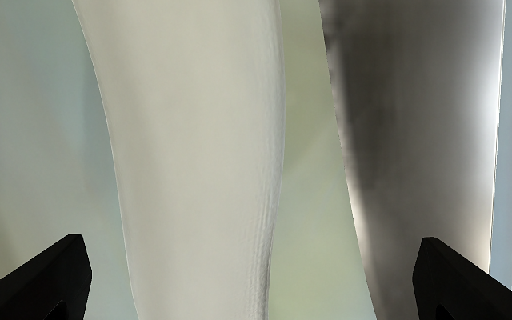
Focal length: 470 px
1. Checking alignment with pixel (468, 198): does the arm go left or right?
right
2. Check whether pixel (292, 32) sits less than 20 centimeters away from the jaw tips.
Yes
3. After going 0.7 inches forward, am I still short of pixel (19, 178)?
Yes
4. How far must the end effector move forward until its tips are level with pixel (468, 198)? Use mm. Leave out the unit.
38
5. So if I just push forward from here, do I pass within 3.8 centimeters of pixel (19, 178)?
No
